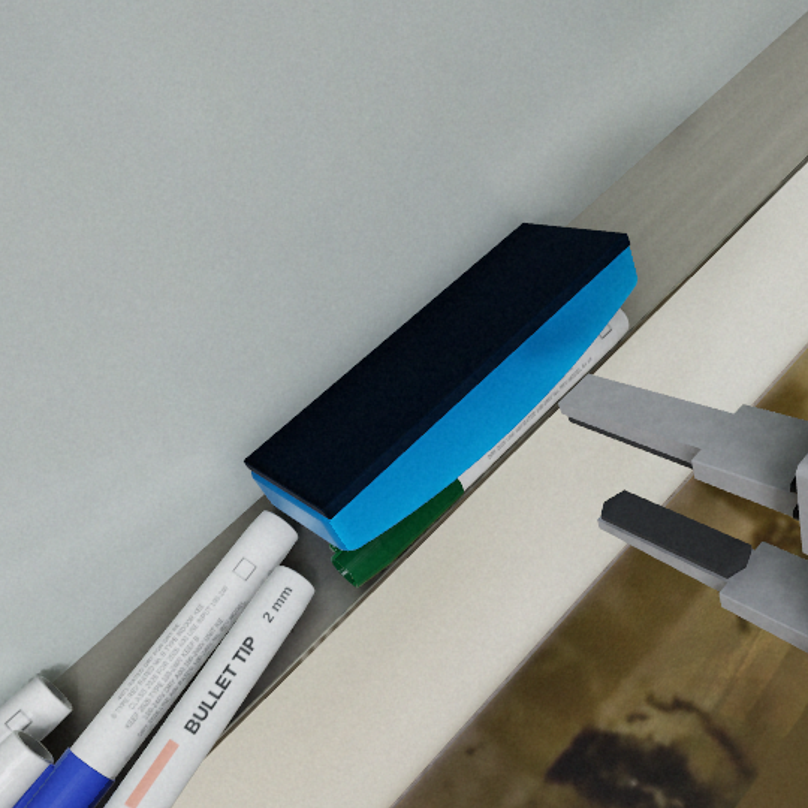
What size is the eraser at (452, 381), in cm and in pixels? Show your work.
True size ≈ 15.1 cm
Opposite edges: (293, 517), (626, 234)
Apparent size = √((626 - 293)² + (517 - 234)²) = 437 px
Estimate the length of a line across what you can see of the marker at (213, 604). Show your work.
True size ≈ 9.5 cm
Opposite edges: (90, 765), (281, 518)
Apparent size = √((281 - 90)² + (765 - 518)²) = 312 px
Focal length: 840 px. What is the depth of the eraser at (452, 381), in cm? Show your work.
Depth = focal length · true size / apparent size = 840 · 15.1 / 437 = 29.0 cm
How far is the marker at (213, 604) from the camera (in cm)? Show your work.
Depth = focal length · true size / apparent size = 840 · 9.5 / 312 = 25.6 cm
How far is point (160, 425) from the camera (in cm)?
24.1
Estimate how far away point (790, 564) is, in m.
0.228
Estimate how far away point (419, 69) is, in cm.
23.2
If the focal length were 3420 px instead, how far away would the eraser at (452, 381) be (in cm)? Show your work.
Depth = focal length · true size / apparent size = 3420 · 15.1 / 437 = 118.2 cm
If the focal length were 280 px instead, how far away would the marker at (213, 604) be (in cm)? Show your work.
Depth = focal length · true size / apparent size = 280 · 9.5 / 312 = 8.5 cm
